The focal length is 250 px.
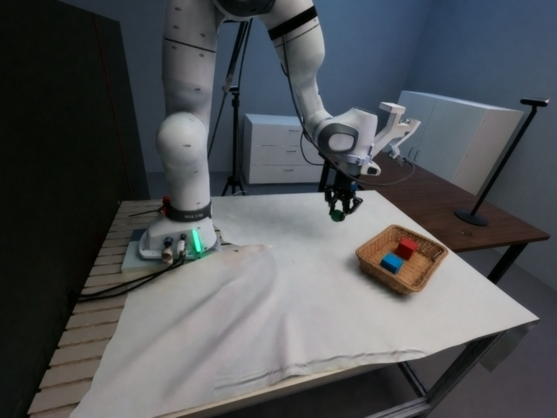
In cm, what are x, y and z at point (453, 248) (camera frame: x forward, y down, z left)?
(103.3, 16.2, -72.0)

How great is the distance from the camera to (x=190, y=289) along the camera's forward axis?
676 millimetres

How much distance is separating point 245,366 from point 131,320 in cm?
28.7

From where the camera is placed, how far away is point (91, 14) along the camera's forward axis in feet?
2.816

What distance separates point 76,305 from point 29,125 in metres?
0.409

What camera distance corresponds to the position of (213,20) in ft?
1.670

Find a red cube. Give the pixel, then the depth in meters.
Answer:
(406, 246), 0.858 meters

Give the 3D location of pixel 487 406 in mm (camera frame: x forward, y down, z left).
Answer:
(1198, 941, -993)

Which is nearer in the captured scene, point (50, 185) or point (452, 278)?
point (50, 185)

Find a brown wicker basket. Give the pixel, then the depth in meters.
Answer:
[412,281], 0.785 meters

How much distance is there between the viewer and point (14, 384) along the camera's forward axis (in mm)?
428

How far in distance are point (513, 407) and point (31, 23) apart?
2231 millimetres

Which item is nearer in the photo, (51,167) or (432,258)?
(51,167)

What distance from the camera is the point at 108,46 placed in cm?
101.4

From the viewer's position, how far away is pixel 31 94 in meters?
0.515

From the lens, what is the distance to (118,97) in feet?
3.629

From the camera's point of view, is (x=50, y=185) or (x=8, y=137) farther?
(x=50, y=185)

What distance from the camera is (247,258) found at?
79.9 cm

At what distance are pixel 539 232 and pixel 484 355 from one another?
81.0cm
